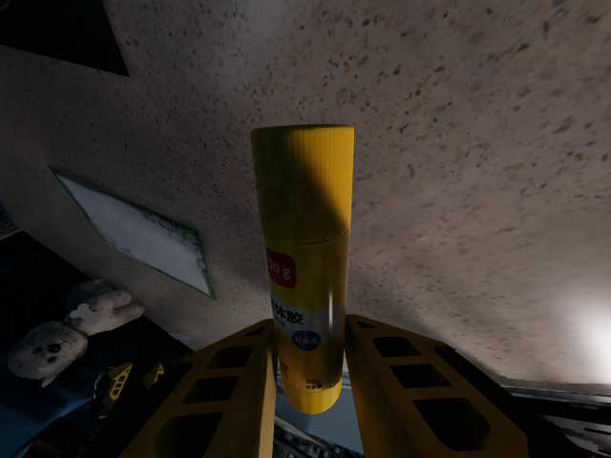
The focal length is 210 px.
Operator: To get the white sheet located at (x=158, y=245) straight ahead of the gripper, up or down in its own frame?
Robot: down
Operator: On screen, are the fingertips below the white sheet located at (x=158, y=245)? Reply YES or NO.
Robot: YES
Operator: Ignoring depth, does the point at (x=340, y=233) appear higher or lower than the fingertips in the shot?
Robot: higher
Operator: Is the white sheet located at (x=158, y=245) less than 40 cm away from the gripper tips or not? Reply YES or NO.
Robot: YES
